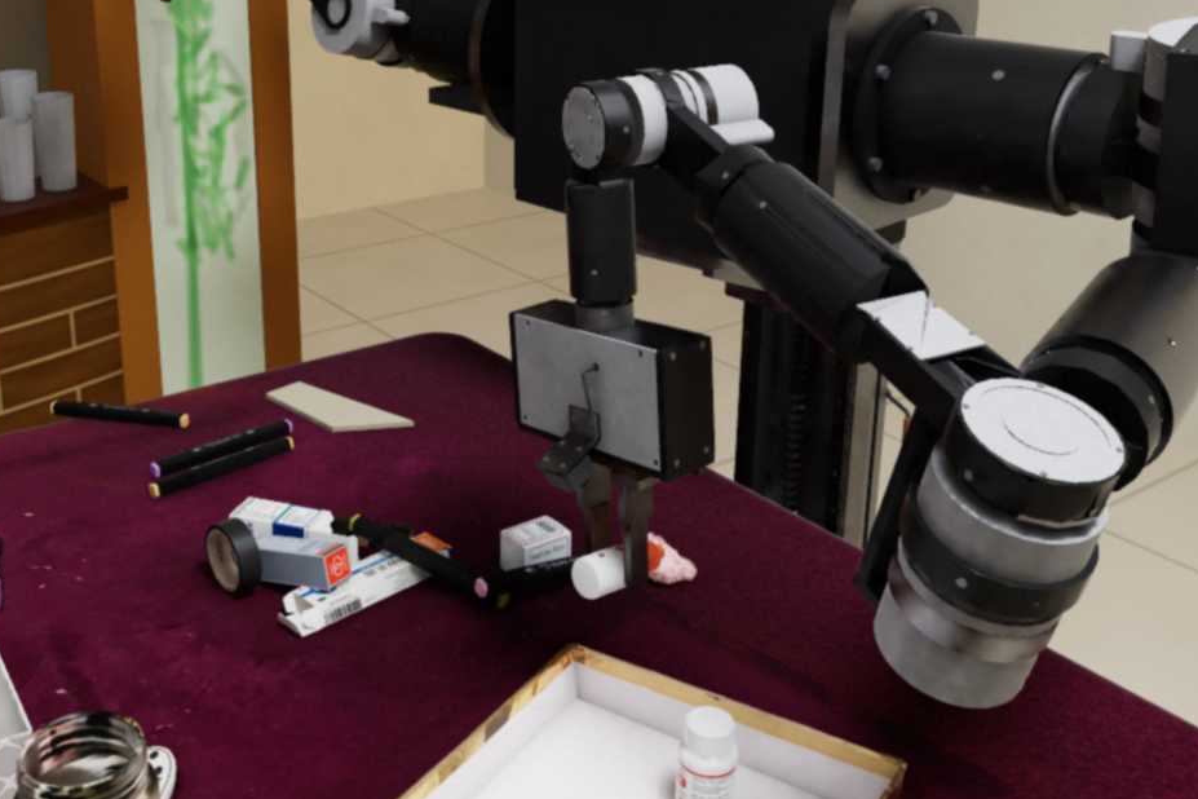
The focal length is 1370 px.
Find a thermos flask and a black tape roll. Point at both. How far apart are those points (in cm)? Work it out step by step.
Thermos flask: at (87, 766), depth: about 65.4 cm
Black tape roll: at (225, 573), depth: about 109.1 cm
Gap across the image: about 3.4 cm
Depth gap = 109.1 - 65.4 = 43.7 cm
Distance = sqrt(gap across the image^2 + depth gap^2) = sqrt(3.4^2 + 43.7^2) = 43.8 cm
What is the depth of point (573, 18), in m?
1.222
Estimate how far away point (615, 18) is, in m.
1.185
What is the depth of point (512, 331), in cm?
92.0
